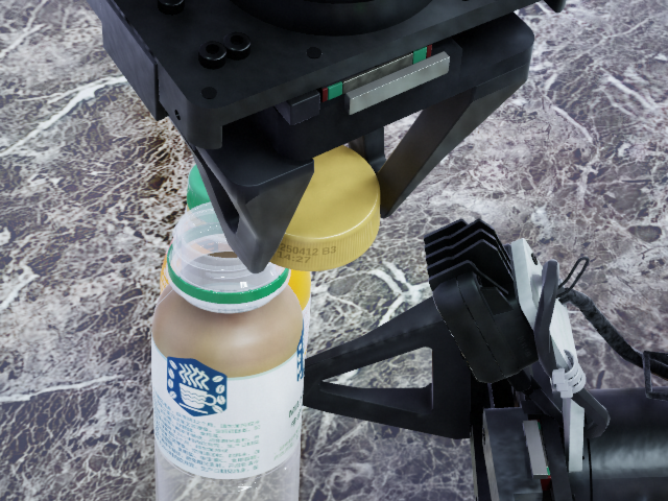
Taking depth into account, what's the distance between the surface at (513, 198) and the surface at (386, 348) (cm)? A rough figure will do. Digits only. 26
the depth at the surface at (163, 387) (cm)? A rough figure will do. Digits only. 55
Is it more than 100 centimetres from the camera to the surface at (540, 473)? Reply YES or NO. NO
